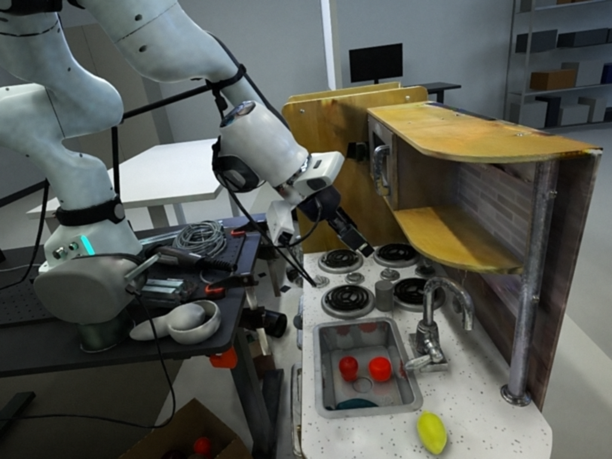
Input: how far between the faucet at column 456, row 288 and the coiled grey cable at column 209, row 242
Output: It comes to 58.1 cm.
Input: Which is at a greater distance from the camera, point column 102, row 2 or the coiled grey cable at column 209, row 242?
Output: That would be the coiled grey cable at column 209, row 242.
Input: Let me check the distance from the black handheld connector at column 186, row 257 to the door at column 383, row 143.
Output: Looks like 52.4 cm.
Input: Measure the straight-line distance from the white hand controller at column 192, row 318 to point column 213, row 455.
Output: The distance is about 79.2 cm.
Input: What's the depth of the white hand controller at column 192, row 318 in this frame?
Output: Estimated at 63.7 cm.
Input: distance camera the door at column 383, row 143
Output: Roughly 85.6 cm from the viewpoint.
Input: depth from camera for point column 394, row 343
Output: Roughly 77.5 cm.
